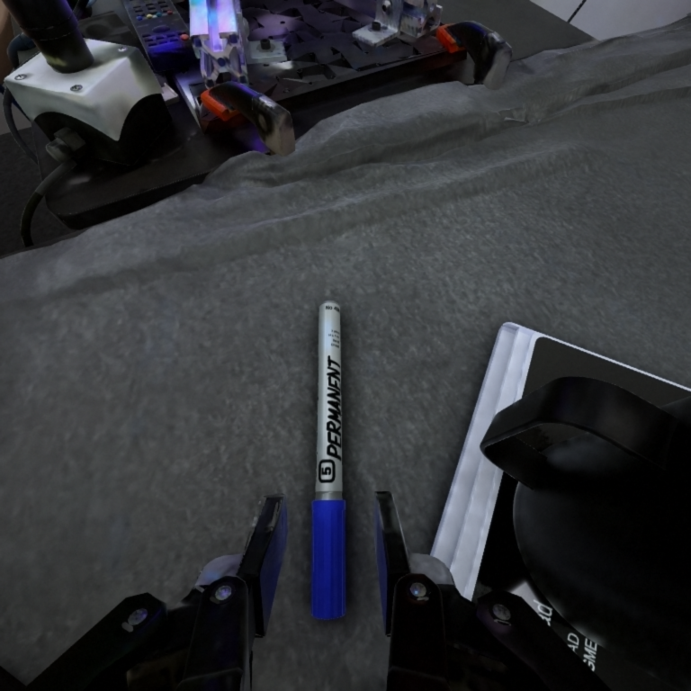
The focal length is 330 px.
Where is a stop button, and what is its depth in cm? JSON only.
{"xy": [86, 105], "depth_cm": 24.0}
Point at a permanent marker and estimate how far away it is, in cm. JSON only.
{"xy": [325, 413], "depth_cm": 17.9}
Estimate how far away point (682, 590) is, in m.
0.070
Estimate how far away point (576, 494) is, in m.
0.106
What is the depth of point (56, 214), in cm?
26.1
